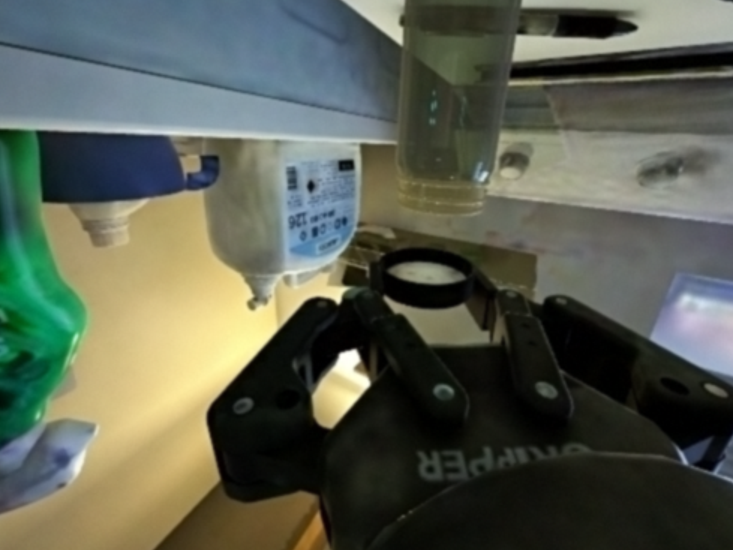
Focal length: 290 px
Query: More than 20 centimeters between the camera and the jar lid at (x=411, y=273)?
Result: No.
Query: Depth estimate for the translucent jar at (x=462, y=62), please. Answer in cm. Reply in plain English.
Result: The translucent jar at (x=462, y=62) lies at roughly 9.5 centimeters from the camera.
Query: Which one is more distant from the lens: the surface at (x=261, y=123) or the surface at (x=311, y=474)? Reply in plain English.
Result: Between the surface at (x=311, y=474) and the surface at (x=261, y=123), the one that lies farther from the camera is the surface at (x=261, y=123).
Query: How far does the surface at (x=492, y=198) lie from the point of view of this shot? Answer in cm. Reply in plain English.
Result: The camera is separated from the surface at (x=492, y=198) by 76.4 centimeters.
